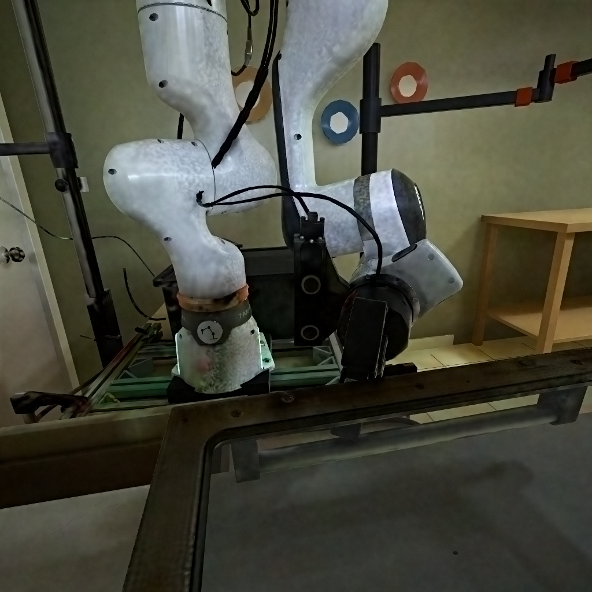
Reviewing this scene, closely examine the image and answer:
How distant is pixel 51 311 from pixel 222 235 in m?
0.923

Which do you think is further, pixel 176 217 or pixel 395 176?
pixel 176 217

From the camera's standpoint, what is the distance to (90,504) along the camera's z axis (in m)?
0.258

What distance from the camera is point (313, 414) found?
221 mm

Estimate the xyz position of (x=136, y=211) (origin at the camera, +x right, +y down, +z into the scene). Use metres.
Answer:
(-0.210, -0.111, 0.444)

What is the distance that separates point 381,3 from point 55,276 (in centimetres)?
165.3

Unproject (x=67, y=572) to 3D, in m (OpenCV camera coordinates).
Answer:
(-0.143, 0.174, 0.212)

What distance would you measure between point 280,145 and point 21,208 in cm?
136.0

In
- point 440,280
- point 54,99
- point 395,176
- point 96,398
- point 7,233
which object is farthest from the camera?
point 7,233

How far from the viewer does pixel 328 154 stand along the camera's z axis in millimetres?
1950

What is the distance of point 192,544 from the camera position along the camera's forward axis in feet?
0.485

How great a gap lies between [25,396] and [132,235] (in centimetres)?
152.7

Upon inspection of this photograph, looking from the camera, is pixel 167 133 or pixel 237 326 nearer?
pixel 237 326

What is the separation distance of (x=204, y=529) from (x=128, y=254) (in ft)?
6.645

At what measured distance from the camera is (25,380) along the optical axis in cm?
127.3

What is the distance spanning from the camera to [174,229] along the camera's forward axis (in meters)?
0.468

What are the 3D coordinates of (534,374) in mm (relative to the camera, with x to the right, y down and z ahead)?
(176, 58, 250)

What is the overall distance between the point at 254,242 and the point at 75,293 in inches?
38.02

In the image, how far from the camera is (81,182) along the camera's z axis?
0.766 metres

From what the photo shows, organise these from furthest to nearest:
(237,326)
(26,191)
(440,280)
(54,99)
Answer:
(26,191) > (54,99) > (237,326) > (440,280)

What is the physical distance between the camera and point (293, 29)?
361 mm

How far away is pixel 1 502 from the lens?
411mm

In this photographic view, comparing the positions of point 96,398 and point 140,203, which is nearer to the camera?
point 140,203
